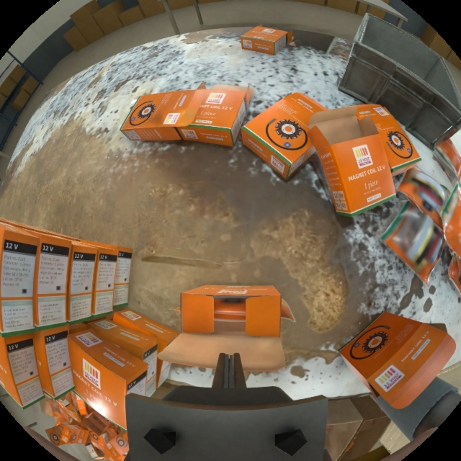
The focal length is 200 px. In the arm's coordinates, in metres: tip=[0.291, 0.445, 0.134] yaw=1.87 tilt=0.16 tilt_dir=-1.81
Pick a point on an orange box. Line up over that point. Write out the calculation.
Orange box: at (385, 361)
Where the gripper would land: (246, 312)
Error right in the image: about 0.179 m
Error up in the image: about -0.058 m
Image right, in the arm's axes = (cos(yaw), sin(yaw)) = (cos(1.87), sin(1.87)) = (-0.295, 0.956)
Image up, in the arm's axes = (-sin(yaw), cos(yaw)) = (-0.956, -0.295)
Move = error right * image right + error up * image up = 0.179 * (-0.295, 0.956) + (-0.058) * (-0.956, -0.295) = (0.003, 0.188) m
New position = tip + move = (0.291, 0.445) + (0.003, 0.188) = (0.294, 0.633) m
Distance to move = sqrt(0.003^2 + 0.188^2) = 0.188 m
Lined up to begin with (within 0.02 m)? 0.188 >= 0.02, so no
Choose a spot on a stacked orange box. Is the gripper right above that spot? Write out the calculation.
Stacked orange box: at (45, 350)
Where the gripper would land: (246, 312)
Error right in the image: about -0.209 m
Error up in the image: about -0.040 m
Image right, in the arm's axes = (cos(yaw), sin(yaw)) = (cos(1.87), sin(1.87)) = (-0.295, 0.956)
Image up, in the arm's axes = (-sin(yaw), cos(yaw)) = (-0.956, -0.295)
Move = error right * image right + error up * image up = -0.209 * (-0.295, 0.956) + (-0.040) * (-0.956, -0.295) = (0.100, -0.188) m
New position = tip + move = (0.291, 0.445) + (0.100, -0.188) = (0.391, 0.257) m
Distance to move = sqrt(0.100^2 + (-0.188)^2) = 0.213 m
Lined up (within 0.02 m)? 0.213 >= 0.02, so no
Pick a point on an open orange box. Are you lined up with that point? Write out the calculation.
Open orange box: at (222, 101)
Where the gripper would land: (246, 312)
Error right in the image: about -0.033 m
Error up in the image: about 0.363 m
Image right, in the arm's axes = (cos(yaw), sin(yaw)) = (cos(1.87), sin(1.87)) = (-0.295, 0.956)
Image up, in the arm's axes = (-sin(yaw), cos(yaw)) = (-0.956, -0.295)
Move = error right * image right + error up * image up = -0.033 * (-0.295, 0.956) + 0.363 * (-0.956, -0.295) = (-0.337, -0.139) m
New position = tip + move = (0.291, 0.445) + (-0.337, -0.139) = (-0.046, 0.306) m
Distance to move = sqrt((-0.337)^2 + (-0.139)^2) = 0.365 m
Lined up (within 0.02 m)? 0.365 >= 0.02, so no
